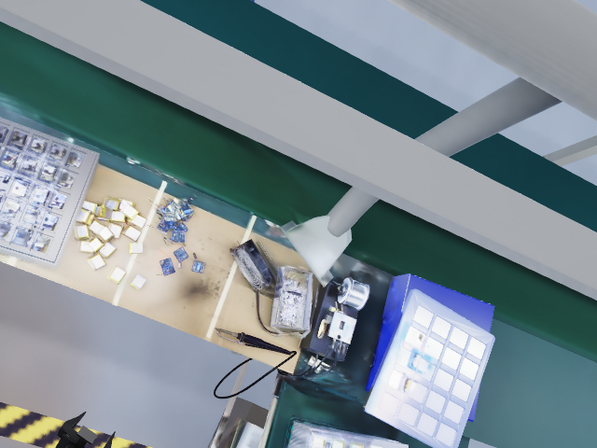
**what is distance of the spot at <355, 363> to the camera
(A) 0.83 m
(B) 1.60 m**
(B)

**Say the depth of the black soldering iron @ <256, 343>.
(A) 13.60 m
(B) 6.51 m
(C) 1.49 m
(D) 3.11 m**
(C)

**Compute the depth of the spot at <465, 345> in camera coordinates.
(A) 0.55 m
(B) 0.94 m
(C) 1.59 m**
(C)

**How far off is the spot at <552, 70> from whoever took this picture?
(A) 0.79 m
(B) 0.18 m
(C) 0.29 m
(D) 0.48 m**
(A)

